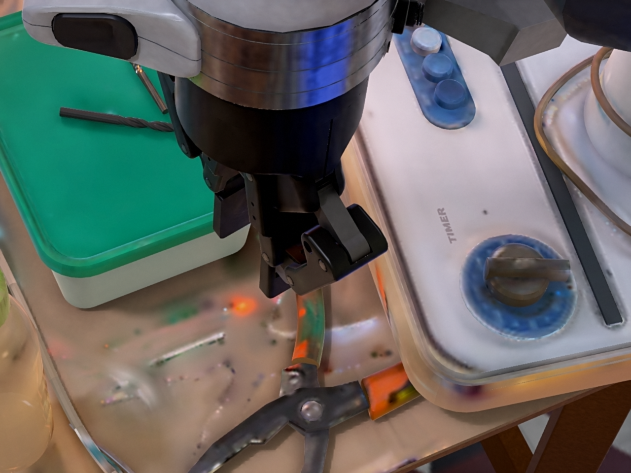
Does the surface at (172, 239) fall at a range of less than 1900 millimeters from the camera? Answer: Yep.
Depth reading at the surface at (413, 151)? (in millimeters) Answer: 867 millimeters.
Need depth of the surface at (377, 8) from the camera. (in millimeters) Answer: 538 millimeters.
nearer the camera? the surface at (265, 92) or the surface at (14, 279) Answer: The surface at (265, 92).
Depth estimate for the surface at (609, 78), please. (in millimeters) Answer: 862 millimeters.
